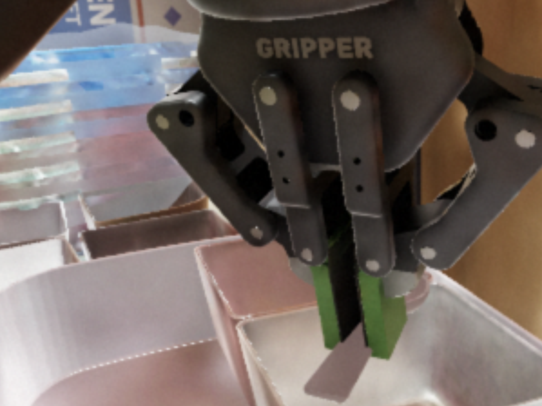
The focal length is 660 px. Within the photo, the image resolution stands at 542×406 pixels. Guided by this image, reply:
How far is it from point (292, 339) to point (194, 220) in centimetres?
23.4

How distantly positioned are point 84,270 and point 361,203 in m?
0.212

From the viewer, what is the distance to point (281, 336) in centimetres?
28.6

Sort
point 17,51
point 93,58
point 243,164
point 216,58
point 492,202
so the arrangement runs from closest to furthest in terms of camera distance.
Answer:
point 17,51, point 492,202, point 216,58, point 243,164, point 93,58

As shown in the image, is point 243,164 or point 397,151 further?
point 243,164

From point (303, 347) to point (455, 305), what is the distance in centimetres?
7.1

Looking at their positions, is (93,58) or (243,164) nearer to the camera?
(243,164)

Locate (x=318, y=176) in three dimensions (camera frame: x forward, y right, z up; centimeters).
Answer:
(20.6, 1.5, 0.8)

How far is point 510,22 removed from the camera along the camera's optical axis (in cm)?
43.8

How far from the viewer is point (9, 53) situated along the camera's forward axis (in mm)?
147

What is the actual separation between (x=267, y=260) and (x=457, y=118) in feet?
0.756

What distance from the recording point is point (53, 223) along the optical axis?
0.565m

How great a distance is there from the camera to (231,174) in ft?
0.729

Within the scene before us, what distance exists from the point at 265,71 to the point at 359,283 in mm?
76

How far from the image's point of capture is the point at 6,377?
1.032ft

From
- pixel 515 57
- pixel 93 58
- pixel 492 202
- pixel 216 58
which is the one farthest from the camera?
pixel 93 58

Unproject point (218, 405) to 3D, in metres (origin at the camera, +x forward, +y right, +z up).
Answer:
(0.321, -0.026, -0.099)

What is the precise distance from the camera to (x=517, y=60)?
0.435 m

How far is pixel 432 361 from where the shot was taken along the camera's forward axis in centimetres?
30.7

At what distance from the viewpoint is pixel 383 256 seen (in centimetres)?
20.3

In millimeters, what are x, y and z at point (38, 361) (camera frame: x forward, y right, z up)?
(347, -120, -82)

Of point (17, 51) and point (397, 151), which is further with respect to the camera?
point (397, 151)

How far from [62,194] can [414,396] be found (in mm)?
370
